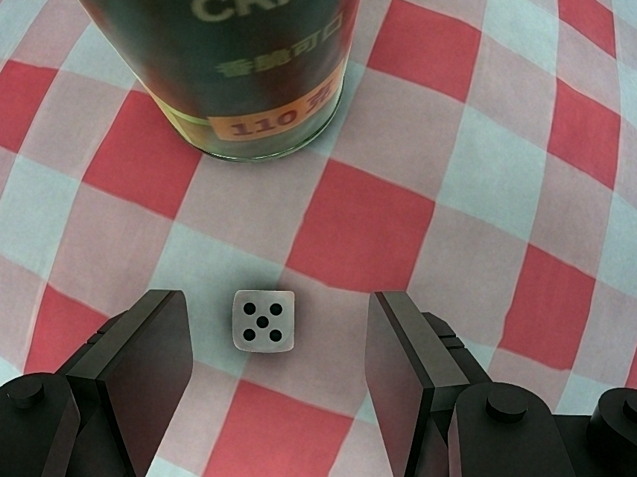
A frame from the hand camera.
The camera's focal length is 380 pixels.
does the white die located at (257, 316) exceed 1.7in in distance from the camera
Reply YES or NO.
YES.
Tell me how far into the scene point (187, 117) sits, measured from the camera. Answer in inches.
3.7
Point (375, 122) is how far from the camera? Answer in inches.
5.2
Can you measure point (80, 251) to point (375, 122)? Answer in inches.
4.5
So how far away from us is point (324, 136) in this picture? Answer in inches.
5.1
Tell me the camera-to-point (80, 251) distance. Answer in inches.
4.6
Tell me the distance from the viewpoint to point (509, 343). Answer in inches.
4.9
